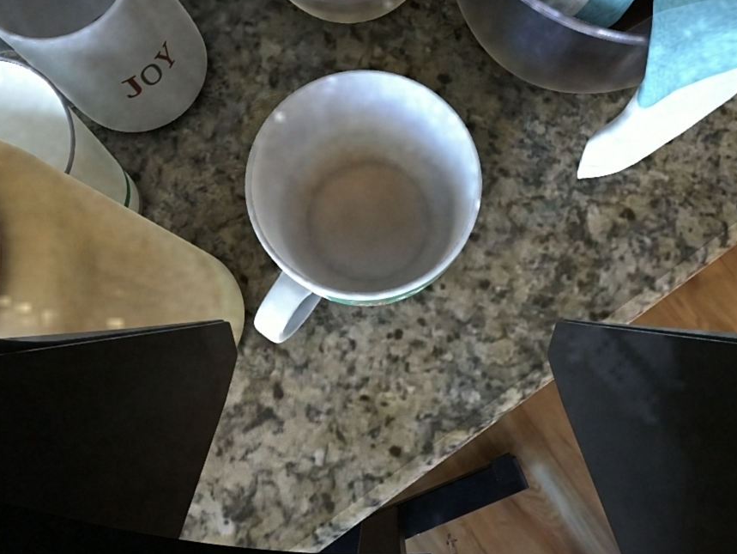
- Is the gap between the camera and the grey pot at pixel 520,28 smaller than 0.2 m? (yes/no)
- No.
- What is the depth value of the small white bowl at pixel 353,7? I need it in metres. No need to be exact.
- Roughly 0.32 m.
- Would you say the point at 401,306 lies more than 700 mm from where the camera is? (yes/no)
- No.
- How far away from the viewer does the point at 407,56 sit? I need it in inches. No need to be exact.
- Roughly 15 in.
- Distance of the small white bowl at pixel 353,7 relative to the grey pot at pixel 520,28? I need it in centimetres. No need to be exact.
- Roughly 10 cm.
